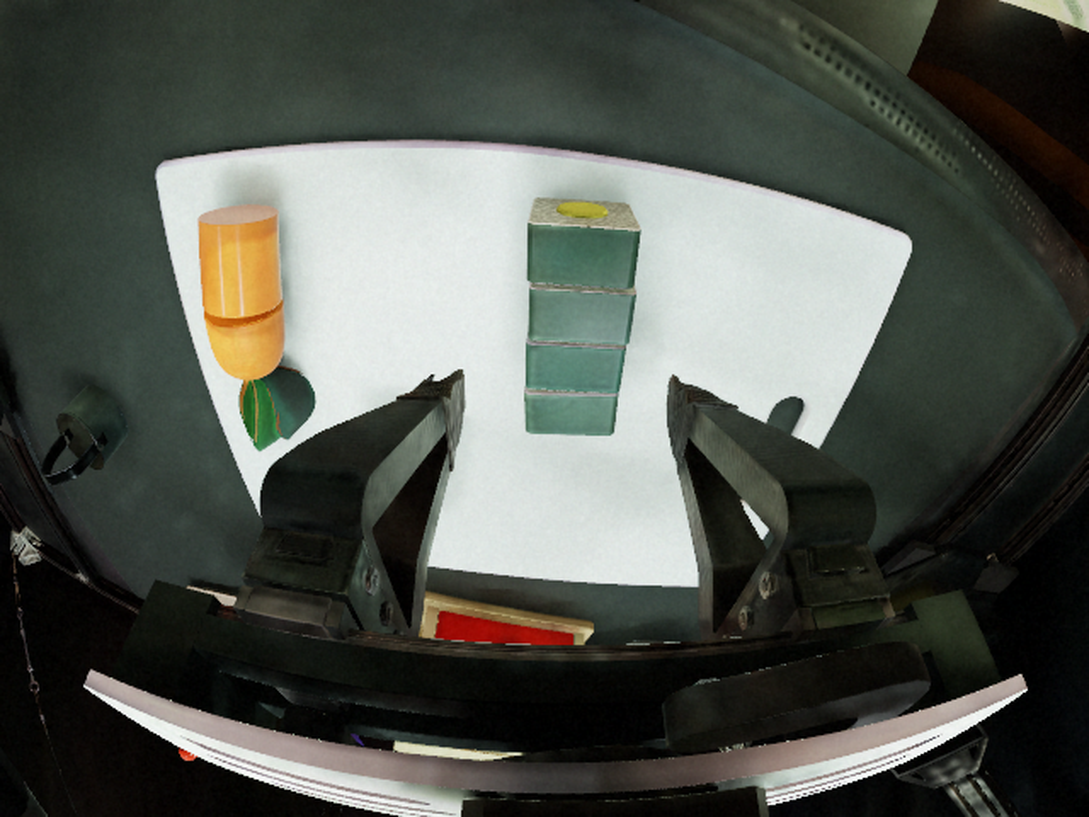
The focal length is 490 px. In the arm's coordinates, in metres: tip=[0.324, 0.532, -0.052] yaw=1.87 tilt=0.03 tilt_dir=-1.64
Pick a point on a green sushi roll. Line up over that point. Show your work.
Green sushi roll: pixel (579, 251)
Spot straight below the gripper: (567, 333)
Error right in the picture ≈ 0.002 m
Error up in the picture ≈ 0.032 m
Picture right, in the arm's axes = (cos(yaw), sin(yaw)) = (cos(1.87), sin(1.87)) = (-0.295, 0.956)
Picture up, in the arm's axes = (-sin(yaw), cos(yaw)) = (-0.956, -0.295)
Move = error right * picture right + error up * picture up = 0.002 * (-0.295, 0.956) + 0.032 * (-0.956, -0.295) = (-0.031, -0.008) m
Target = tip + move = (0.324, 0.532) + (-0.031, -0.008) = (0.293, 0.524) m
Length of the move = sqrt((-0.031)^2 + (-0.008)^2) = 0.032 m
Already lined up (within 0.02 m)? 0.032 >= 0.02, so no
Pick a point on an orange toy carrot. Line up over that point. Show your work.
Orange toy carrot: pixel (269, 399)
Spot straight below the gripper: (567, 333)
Error right in the picture ≈ -0.144 m
Error up in the picture ≈ -0.050 m
Picture right, in the arm's axes = (cos(yaw), sin(yaw)) = (cos(1.87), sin(1.87)) = (-0.295, 0.956)
Picture up, in the arm's axes = (-sin(yaw), cos(yaw)) = (-0.956, -0.295)
Move = error right * picture right + error up * picture up = -0.144 * (-0.295, 0.956) + (-0.050) * (-0.956, -0.295) = (0.090, -0.123) m
Target = tip + move = (0.324, 0.532) + (0.090, -0.123) = (0.414, 0.409) m
Length of the move = sqrt(0.090^2 + (-0.123)^2) = 0.152 m
Already lined up (within 0.02 m)? 0.152 >= 0.02, so no
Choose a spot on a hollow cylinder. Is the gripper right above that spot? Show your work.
Hollow cylinder: pixel (99, 421)
Spot straight below the gripper: (567, 333)
Error right in the picture ≈ -0.322 m
Error up in the picture ≈ -0.083 m
Picture right, in the arm's axes = (cos(yaw), sin(yaw)) = (cos(1.87), sin(1.87)) = (-0.295, 0.956)
Picture up, in the arm's axes = (-sin(yaw), cos(yaw)) = (-0.956, -0.295)
Move = error right * picture right + error up * picture up = -0.322 * (-0.295, 0.956) + (-0.083) * (-0.956, -0.295) = (0.174, -0.283) m
Target = tip + move = (0.324, 0.532) + (0.174, -0.283) = (0.498, 0.249) m
Length of the move = sqrt(0.174^2 + (-0.283)^2) = 0.332 m
Lined up (within 0.02 m)? 0.332 >= 0.02, so no
